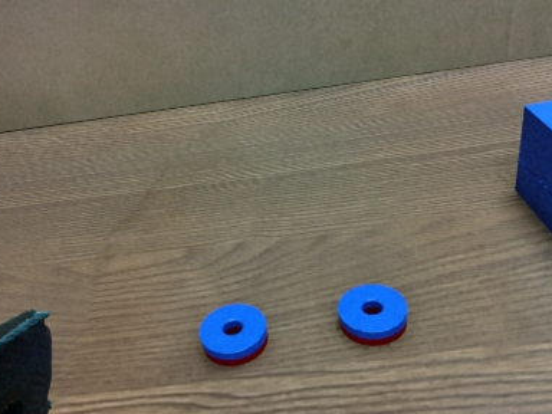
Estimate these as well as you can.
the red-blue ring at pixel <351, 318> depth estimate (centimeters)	32
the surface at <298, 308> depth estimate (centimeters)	35
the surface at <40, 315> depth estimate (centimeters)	9
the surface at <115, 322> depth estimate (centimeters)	36
